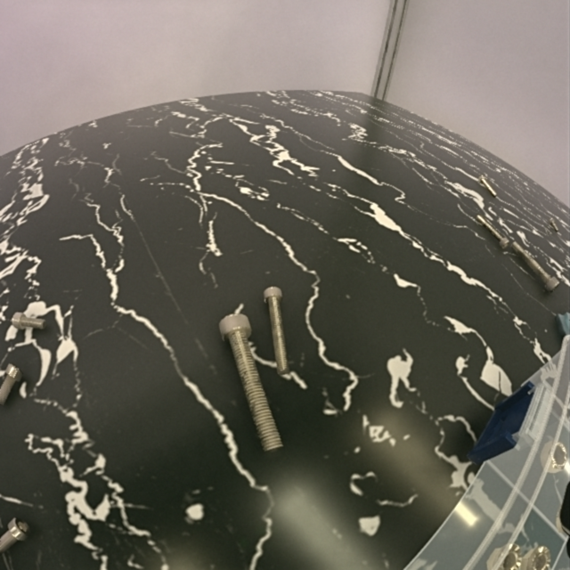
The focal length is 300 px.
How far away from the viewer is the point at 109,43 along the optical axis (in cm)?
23.7

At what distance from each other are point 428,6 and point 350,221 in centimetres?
63.4

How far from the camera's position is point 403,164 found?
0.240 m

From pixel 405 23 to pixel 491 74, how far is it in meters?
0.226

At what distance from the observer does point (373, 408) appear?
0.295 ft

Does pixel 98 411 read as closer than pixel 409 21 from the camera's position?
Yes

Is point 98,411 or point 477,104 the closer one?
point 98,411

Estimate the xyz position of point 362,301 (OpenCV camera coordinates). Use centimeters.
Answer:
(3.3, 0.7, 12.2)

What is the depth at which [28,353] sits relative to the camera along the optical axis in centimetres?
8.4

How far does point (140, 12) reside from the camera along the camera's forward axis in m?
0.230

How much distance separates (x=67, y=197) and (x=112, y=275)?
0.325ft

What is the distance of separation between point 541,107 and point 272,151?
514mm

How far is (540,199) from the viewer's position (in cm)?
27.4

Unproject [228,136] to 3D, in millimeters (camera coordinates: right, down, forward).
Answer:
(-50, -132, 238)

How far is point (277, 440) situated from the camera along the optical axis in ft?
0.248

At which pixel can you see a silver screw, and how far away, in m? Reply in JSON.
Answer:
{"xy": [269, 437], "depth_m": 0.076}

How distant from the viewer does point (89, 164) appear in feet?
0.630
